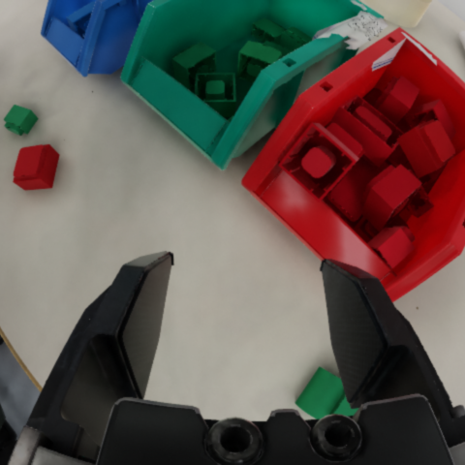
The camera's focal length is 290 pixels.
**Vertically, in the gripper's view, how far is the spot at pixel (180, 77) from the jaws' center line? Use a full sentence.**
To bring the jaws onto the spot at pixel (180, 77) vertically in the wrist view, the gripper should travel 0.075 m up.

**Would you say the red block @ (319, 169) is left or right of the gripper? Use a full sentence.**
For alignment with the red block @ (319, 169), the direction of travel is right.

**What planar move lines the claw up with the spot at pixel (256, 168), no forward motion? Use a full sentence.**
Pointing the fingers straight at the spot at pixel (256, 168) calls for a shift of 0.007 m right and 0.017 m up.

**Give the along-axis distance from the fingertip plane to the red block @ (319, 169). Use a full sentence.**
In the gripper's forward direction, the gap from the tips to the red block @ (319, 169) measures 0.059 m.

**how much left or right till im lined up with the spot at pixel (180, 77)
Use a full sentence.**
Centering the tool tip on the spot at pixel (180, 77) calls for a sideways translation of 0.052 m left.

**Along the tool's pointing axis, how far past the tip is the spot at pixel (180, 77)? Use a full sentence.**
The spot at pixel (180, 77) lies ahead of the gripper tips, along the gripper axis, by 0.159 m.

